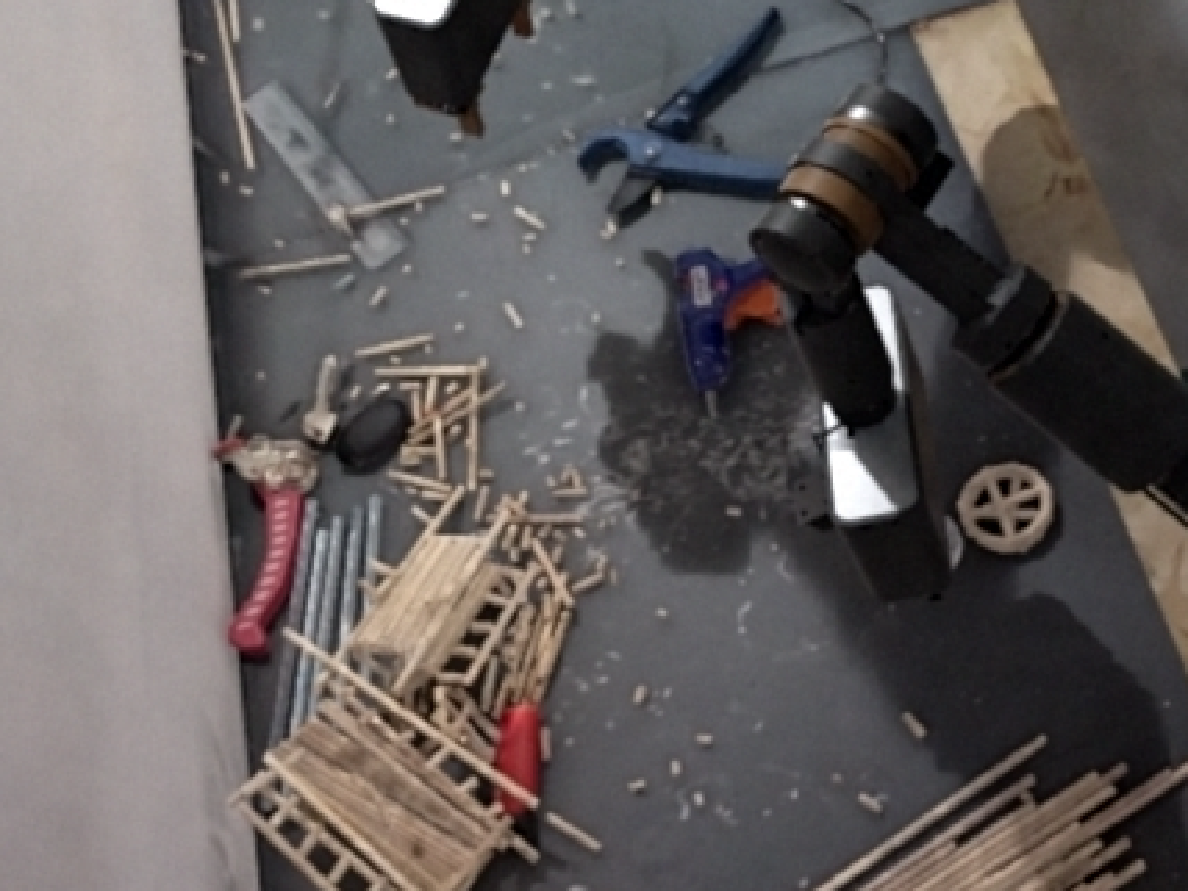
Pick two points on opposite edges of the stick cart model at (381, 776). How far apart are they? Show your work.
True span ≈ 13.8 cm
Endpoints: (298, 865), (463, 689)
Apparent span = sqrt((463 - 298)^2 + (865 - 689)^2) = 241 px
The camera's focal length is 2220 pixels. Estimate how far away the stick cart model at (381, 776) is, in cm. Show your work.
Distance from the camera = focal length * true span / apparent span = 2220 * 13.8 / 241 = 127.1 cm
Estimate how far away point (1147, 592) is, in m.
1.256
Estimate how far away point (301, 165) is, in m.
1.644
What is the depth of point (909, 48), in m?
1.549
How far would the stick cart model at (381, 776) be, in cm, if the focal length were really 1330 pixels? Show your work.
Distance from the camera = focal length * true span / apparent span = 1330 * 13.8 / 241 = 76.2 cm
